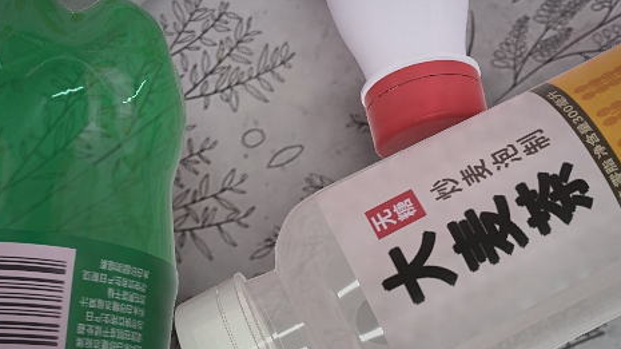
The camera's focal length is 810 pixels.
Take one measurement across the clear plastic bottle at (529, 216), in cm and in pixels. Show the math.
Physical span ≈ 5.5 cm
Opposite edges: (478, 114), (587, 332)
Apparent span = √((587 - 478)² + (332 - 114)²) = 244 px
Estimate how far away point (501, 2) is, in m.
0.248
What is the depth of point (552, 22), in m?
0.245
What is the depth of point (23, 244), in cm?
16.9
